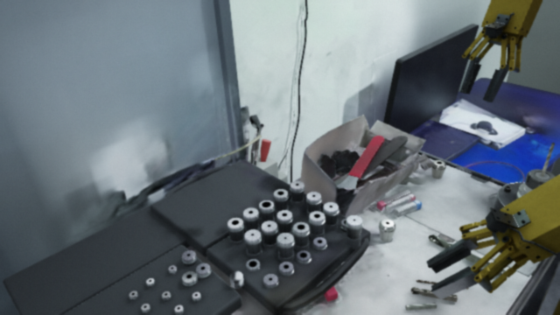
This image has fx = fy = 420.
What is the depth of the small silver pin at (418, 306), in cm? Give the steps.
Physical size ≈ 5.2 cm
Edges: (405, 307), (437, 305)
Apparent size = √((437 − 405)² + (307 − 305)²) = 32 px
Distance = focal length × physical size / apparent size = 420 × 5.2 / 32 = 68.2 cm
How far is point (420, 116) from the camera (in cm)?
178.6
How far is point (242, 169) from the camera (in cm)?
98.2
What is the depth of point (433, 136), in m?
1.755
